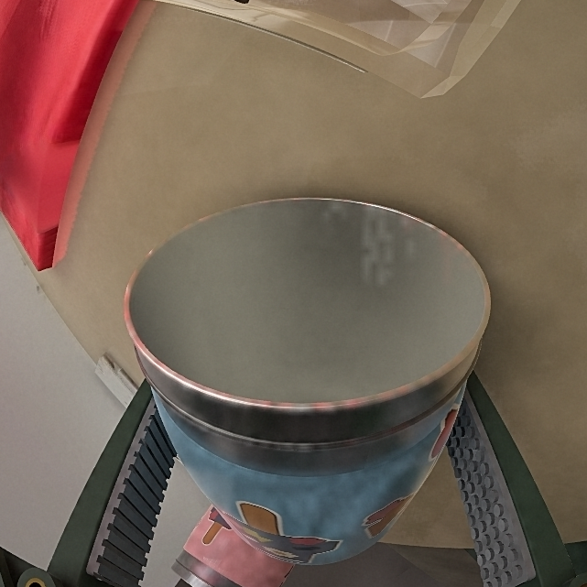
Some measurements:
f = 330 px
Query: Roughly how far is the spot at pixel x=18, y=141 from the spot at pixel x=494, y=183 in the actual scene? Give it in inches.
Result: That's roughly 10.4 inches.
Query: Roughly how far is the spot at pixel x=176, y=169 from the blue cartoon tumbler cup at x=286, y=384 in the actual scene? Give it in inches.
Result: That's roughly 4.2 inches.
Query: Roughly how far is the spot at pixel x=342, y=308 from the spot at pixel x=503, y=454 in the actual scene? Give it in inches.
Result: That's roughly 3.0 inches.
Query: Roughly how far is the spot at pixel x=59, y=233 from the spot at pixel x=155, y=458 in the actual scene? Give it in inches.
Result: That's roughly 9.6 inches.
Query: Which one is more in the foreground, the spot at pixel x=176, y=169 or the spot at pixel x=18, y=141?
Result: The spot at pixel x=176, y=169 is closer to the camera.
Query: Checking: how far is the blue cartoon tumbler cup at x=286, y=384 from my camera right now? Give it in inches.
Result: Somewhere near 5.8 inches.
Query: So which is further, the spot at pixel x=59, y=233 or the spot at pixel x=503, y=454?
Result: I think the spot at pixel x=59, y=233.
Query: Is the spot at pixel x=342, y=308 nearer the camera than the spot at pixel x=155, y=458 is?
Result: No.
